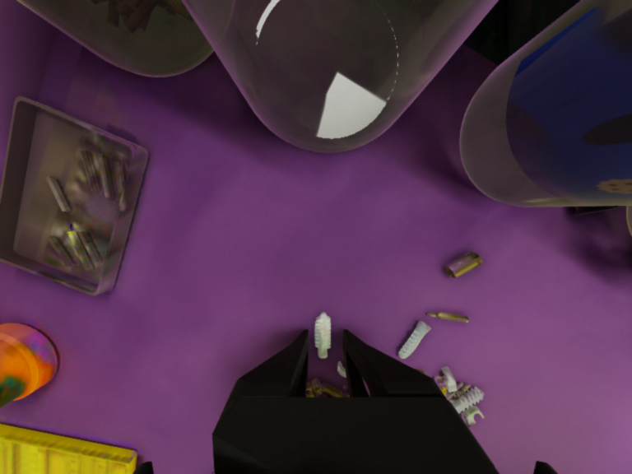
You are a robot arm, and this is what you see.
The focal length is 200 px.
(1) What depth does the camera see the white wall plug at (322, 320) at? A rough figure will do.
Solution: 14 cm
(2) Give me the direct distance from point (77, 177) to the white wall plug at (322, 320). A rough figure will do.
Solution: 19 cm
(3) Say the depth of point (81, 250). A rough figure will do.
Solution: 13 cm
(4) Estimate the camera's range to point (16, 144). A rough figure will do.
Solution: 12 cm
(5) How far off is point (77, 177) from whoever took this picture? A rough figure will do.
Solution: 13 cm
